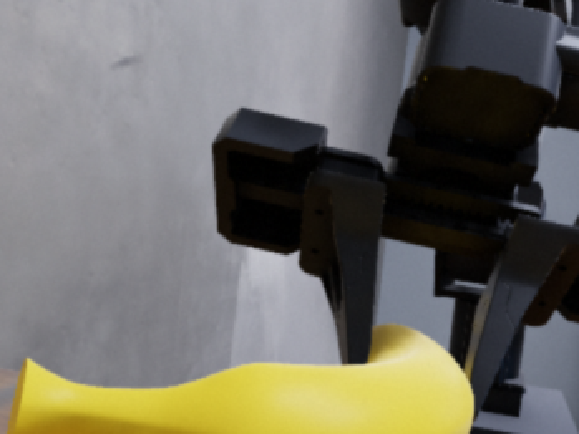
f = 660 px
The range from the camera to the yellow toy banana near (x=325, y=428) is 13.7 cm.
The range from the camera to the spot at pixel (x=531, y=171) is 24.8 cm.
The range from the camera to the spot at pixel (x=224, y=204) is 27.7 cm.
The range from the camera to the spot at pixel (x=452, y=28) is 21.7 cm.
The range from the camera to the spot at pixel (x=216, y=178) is 26.7 cm.
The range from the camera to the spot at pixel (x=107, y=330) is 92.0 cm.
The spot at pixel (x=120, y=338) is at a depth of 95.3 cm.
